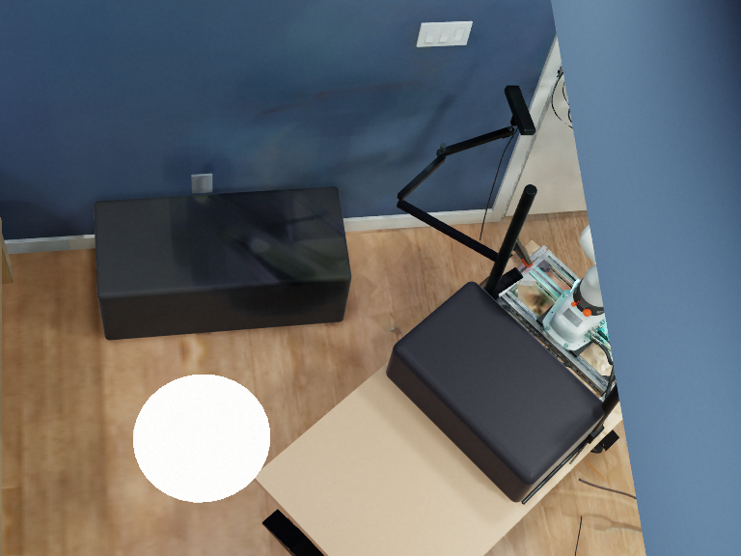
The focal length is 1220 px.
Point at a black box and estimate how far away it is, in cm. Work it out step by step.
Pixel: (176, 240)
Opposite edges: (96, 271), (348, 251)
Span in pixels = √((348 - 96)² + (271 - 251)²) = 253 px
Actual span ≈ 87.4 cm
Depth = focal length · actual span / span in pixels = 1220 · 87.4 / 253 = 421.5 cm
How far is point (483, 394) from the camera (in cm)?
347.5
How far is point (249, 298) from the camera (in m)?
4.302
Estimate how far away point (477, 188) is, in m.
4.647
